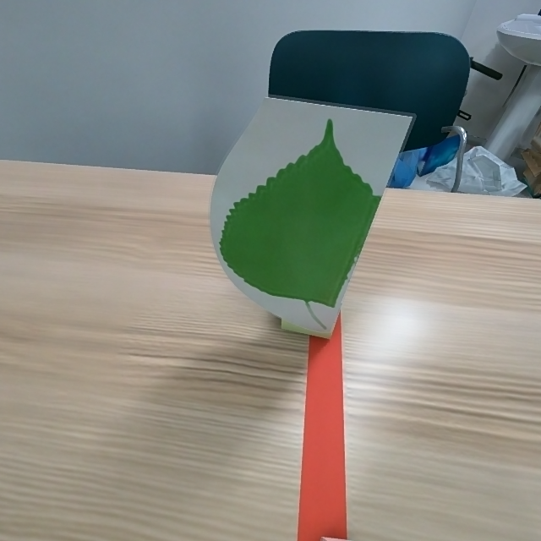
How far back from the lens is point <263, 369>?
158 millimetres
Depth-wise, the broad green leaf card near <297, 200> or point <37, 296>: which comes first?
The broad green leaf card near <297, 200>
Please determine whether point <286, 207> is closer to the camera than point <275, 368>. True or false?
True
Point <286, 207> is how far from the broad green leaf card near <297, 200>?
5 millimetres
